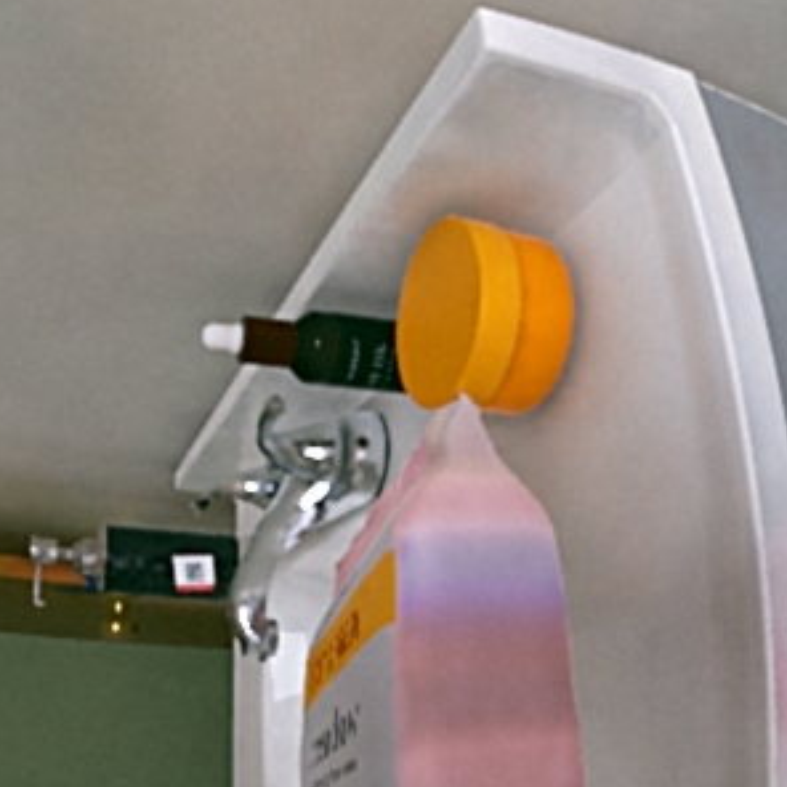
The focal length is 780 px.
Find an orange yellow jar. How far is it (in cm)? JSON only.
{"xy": [549, 317], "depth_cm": 26.3}
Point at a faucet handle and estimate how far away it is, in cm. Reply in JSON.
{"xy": [325, 448], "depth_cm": 42.0}
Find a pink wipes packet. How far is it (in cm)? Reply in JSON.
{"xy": [485, 681], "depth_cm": 12.3}
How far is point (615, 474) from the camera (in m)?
0.237
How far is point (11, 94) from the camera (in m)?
0.271
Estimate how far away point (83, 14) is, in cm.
23.6
